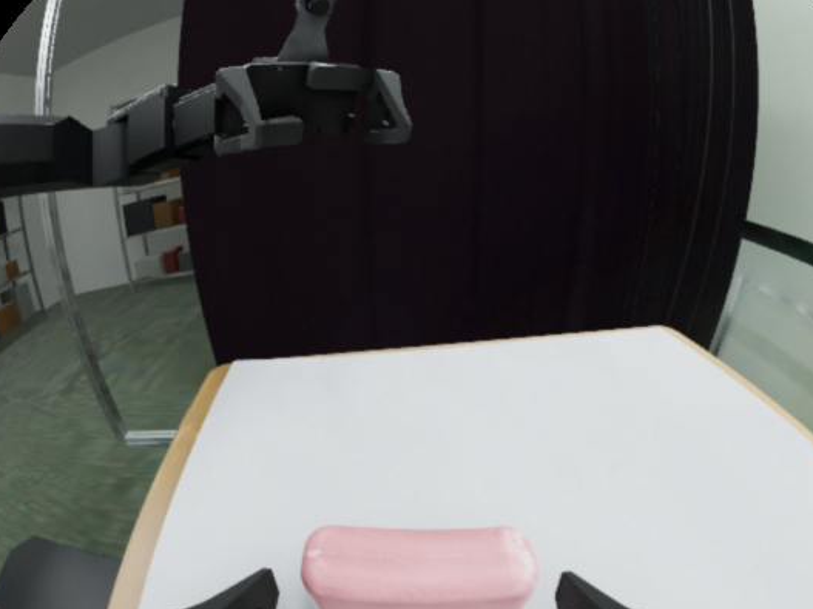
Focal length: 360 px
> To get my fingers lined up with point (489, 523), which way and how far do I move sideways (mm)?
Close to 37 millimetres to the right.
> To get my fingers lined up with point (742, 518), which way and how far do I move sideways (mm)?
Close to 200 millimetres to the right.
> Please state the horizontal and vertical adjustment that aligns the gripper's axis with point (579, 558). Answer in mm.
It's 80 millimetres to the right and 31 millimetres down.
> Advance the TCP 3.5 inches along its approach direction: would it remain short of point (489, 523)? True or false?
False.
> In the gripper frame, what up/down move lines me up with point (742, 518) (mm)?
Move the gripper 33 millimetres down.
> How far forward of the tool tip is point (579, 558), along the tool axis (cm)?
4.0 centimetres forward.
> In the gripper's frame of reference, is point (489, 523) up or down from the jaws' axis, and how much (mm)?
Move the gripper 23 millimetres down.
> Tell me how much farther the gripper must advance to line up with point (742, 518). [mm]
Looks like 37 millimetres.
